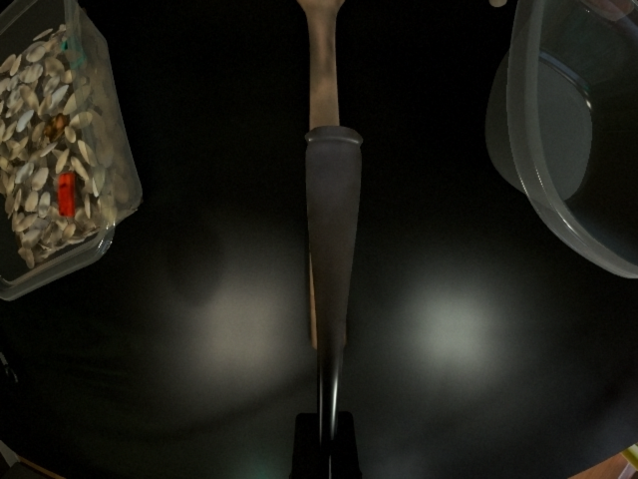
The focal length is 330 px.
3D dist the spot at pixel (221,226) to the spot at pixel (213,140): 5.3 cm
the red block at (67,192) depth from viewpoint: 14.7 cm
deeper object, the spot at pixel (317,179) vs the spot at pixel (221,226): the spot at pixel (221,226)
